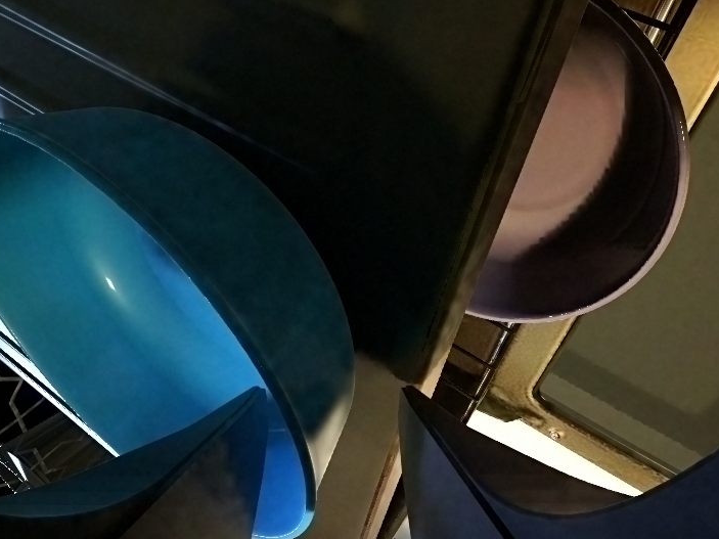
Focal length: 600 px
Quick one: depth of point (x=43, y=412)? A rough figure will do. It's 0.70 m away.
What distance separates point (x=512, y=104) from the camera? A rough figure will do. 0.09 m from the camera.
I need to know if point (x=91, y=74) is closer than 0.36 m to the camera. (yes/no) yes
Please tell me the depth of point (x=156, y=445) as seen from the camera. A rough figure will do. Approximately 0.08 m.
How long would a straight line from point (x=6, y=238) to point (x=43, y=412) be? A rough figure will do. Somewhere around 0.63 m.
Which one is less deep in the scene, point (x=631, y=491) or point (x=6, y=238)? Point (x=6, y=238) is closest.
